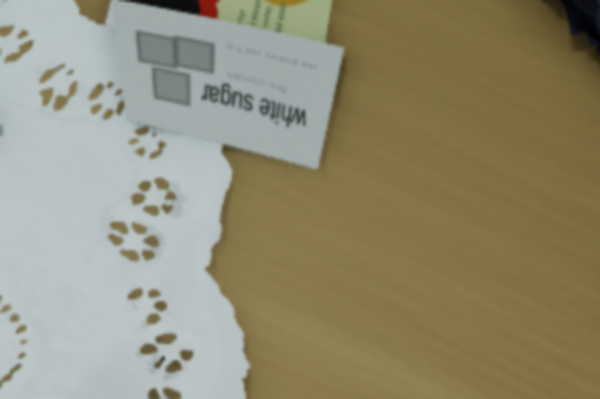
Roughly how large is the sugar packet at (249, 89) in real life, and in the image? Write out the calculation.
Physical span: about 6.5 cm
Opposite edges: (118, 59), (331, 108)
Apparent span = sqrt((331 - 118)^2 + (108 - 59)^2) = 219 px
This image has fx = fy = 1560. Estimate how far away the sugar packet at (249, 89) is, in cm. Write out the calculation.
Distance = focal length * physical span / apparent span = 1560 * 6.5 / 219 = 46.3 cm
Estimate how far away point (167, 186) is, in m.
0.458
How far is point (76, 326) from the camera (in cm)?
44.1
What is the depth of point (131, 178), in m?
0.455
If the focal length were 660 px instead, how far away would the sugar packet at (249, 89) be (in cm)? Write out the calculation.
Distance = focal length * physical span / apparent span = 660 * 6.5 / 219 = 19.6 cm
